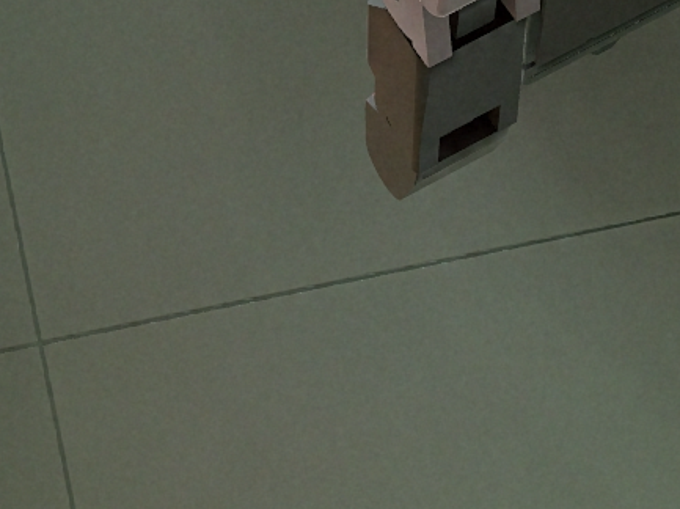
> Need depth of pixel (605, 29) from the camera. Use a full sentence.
Seen from the camera, pixel (605, 29) lies at a depth of 196.2 cm.
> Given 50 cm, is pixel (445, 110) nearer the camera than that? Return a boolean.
False
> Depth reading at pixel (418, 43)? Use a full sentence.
The depth of pixel (418, 43) is 110.5 cm.
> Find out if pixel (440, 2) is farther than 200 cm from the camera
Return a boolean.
False
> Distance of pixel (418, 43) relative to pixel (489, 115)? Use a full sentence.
The actual distance between pixel (489, 115) and pixel (418, 43) is close to 10.1 cm.
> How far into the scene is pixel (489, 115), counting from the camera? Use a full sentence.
From the viewpoint of this photo, pixel (489, 115) is 120.1 cm away.
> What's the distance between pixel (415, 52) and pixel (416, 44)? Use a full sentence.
The actual distance between pixel (415, 52) and pixel (416, 44) is close to 0.7 cm.
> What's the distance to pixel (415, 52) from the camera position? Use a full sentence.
Pixel (415, 52) lies at roughly 111.5 cm from the camera.
